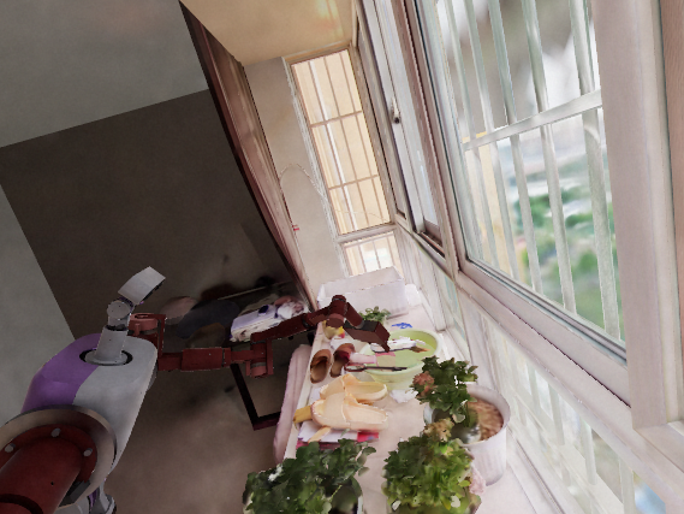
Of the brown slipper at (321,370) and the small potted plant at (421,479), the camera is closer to the small potted plant.
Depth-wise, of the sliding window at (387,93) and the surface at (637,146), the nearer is the surface at (637,146).
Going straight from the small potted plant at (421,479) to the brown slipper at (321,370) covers 38.7 inches.
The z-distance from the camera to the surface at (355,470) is 29.3 inches.
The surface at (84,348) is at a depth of 29.3 inches.
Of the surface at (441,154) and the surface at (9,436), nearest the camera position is the surface at (9,436).
